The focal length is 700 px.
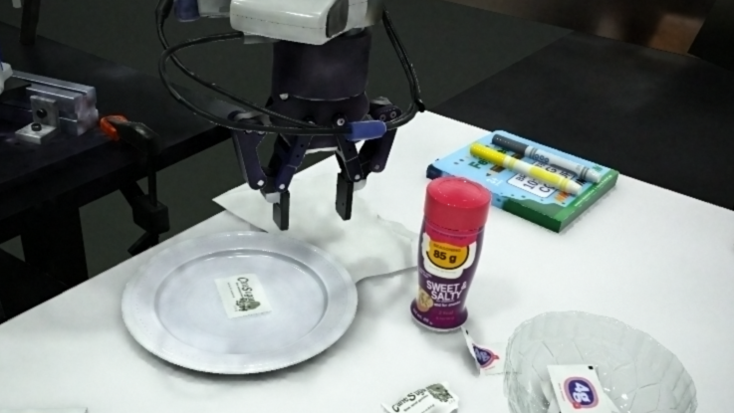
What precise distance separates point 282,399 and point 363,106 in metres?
0.231

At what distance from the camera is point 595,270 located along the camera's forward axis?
2.191 ft

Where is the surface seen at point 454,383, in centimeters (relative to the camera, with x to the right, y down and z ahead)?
(6.5, 13.2, 51.8)

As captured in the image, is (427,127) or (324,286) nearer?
(324,286)

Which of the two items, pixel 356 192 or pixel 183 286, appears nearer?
pixel 183 286

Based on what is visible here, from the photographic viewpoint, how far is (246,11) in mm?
434

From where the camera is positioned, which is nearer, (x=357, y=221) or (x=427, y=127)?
(x=357, y=221)

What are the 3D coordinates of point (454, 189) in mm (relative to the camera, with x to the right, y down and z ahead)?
(66, -13, 525)

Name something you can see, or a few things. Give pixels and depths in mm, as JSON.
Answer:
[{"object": "felt pen", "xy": [568, 165], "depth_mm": 798}, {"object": "purple bottle", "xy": [446, 309], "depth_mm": 558}, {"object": "white plate", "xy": [202, 335], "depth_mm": 538}, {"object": "clear container", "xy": [661, 374], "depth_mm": 485}]

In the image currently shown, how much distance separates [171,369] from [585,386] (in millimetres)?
298

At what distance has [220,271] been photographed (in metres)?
0.613

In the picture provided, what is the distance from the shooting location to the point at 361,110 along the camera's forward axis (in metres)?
0.554

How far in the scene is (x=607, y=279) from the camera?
65.6 cm

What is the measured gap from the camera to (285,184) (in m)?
0.554

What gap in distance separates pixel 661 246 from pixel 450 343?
294 millimetres

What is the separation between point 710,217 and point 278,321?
20.21 inches

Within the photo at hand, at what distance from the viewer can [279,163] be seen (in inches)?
22.40

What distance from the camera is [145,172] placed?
0.788 m
